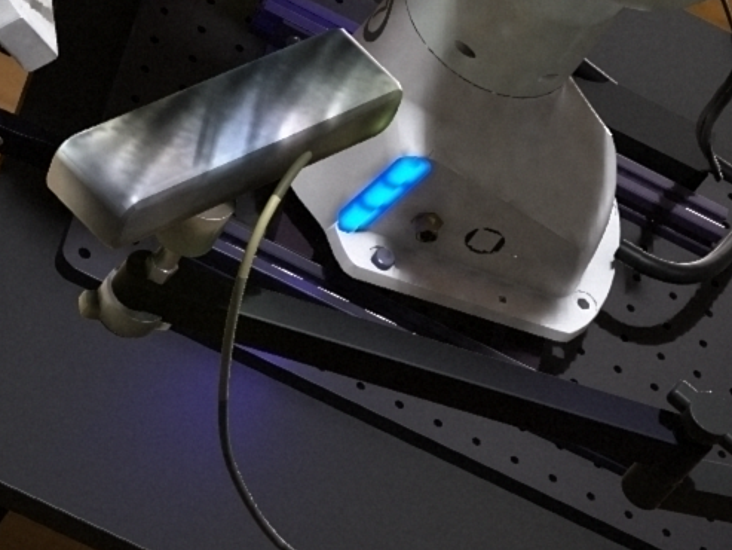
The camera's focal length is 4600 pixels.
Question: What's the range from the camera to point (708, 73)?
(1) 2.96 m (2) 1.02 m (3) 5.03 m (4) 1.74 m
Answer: 1

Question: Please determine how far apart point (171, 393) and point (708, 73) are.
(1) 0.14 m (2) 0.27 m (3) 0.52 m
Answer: 3

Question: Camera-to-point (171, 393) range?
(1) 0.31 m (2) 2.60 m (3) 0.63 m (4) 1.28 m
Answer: 2

